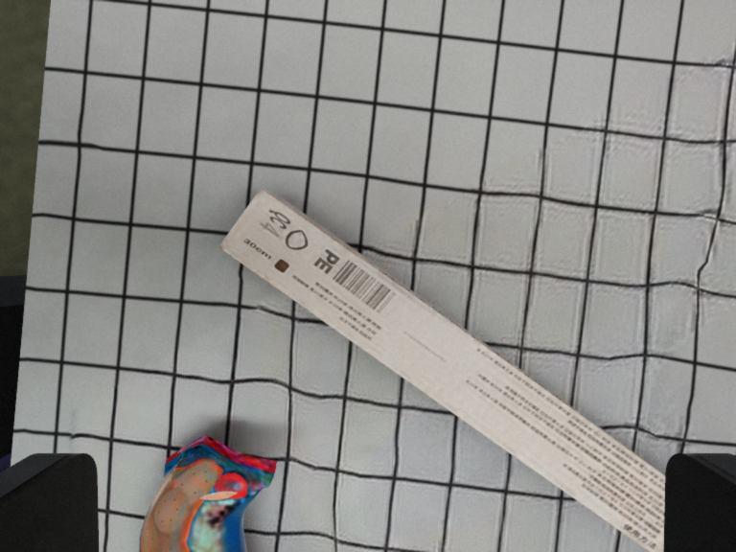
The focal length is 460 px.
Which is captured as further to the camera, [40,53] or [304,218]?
[40,53]

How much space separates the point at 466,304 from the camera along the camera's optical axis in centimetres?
30.1

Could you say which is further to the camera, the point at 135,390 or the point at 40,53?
the point at 40,53

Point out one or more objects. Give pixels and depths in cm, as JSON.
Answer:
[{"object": "blue snack bag", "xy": [199, 504], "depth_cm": 25.8}, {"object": "long white box", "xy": [271, 250], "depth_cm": 25.9}]

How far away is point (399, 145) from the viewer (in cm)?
29.7

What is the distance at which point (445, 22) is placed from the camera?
0.295 meters

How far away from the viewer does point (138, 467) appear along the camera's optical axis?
305 mm

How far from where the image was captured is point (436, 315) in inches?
10.21

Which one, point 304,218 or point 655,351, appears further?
point 655,351

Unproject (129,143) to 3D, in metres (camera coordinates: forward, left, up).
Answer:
(0.298, 0.155, 0.086)

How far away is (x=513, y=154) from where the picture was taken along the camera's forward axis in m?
0.297

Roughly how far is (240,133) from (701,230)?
0.306m

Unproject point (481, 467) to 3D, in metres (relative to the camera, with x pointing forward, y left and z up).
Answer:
(0.304, -0.075, -0.127)

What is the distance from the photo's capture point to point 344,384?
30.3 cm

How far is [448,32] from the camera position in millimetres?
295

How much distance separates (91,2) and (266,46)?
0.382 ft

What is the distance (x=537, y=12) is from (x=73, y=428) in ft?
1.337

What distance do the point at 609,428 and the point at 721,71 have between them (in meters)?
0.243
